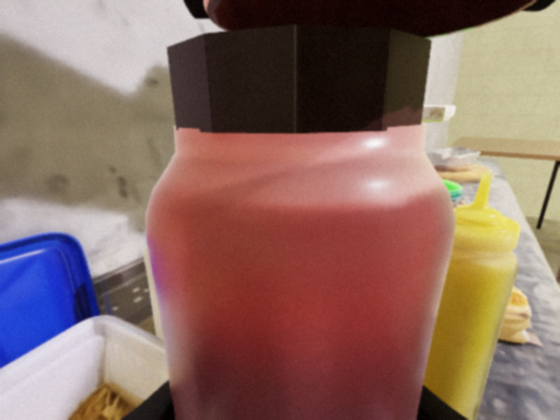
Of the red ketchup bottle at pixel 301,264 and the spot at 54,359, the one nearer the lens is the red ketchup bottle at pixel 301,264.
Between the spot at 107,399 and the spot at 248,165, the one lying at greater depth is the spot at 107,399.
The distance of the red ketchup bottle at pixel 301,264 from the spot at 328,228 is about 6 mm.
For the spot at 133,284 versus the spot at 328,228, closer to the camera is the spot at 328,228.
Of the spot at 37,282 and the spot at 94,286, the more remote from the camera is the spot at 94,286.
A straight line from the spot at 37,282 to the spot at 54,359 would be 66 mm long.
